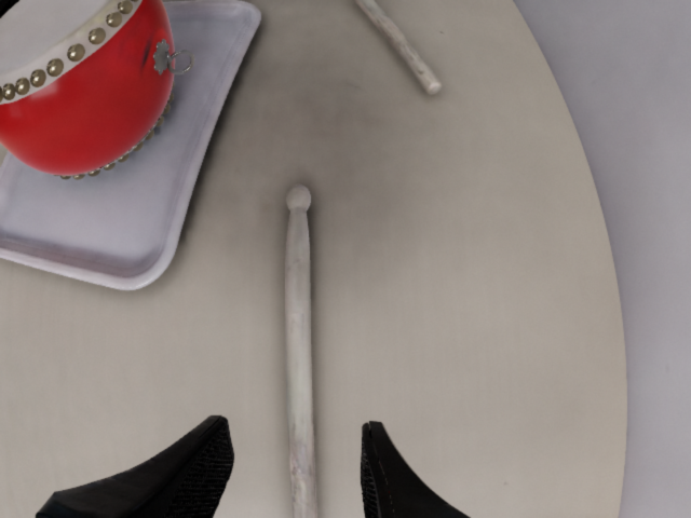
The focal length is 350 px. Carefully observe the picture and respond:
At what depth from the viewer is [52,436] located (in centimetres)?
15.5

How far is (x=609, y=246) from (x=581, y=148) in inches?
3.76

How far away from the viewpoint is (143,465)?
7.1cm

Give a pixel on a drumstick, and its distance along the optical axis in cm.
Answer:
(297,290), 18.7 cm

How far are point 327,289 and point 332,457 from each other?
0.325 ft

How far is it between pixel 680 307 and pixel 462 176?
19.3cm

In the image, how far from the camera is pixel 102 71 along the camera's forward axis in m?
0.127

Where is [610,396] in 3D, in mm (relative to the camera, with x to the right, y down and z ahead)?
(210, 109, 207)

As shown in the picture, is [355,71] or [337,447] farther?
[355,71]

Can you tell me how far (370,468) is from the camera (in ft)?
0.274

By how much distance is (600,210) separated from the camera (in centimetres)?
24.8

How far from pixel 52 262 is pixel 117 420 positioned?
0.109 meters

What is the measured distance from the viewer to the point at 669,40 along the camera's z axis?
0.140 metres

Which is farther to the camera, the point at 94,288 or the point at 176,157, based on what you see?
the point at 176,157

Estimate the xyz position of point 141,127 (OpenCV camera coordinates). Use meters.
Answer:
(-0.126, -0.081, 0.181)

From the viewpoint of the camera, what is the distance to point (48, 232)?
0.611 ft

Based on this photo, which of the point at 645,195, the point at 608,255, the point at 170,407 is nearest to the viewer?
the point at 170,407

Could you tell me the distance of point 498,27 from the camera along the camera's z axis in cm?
29.5
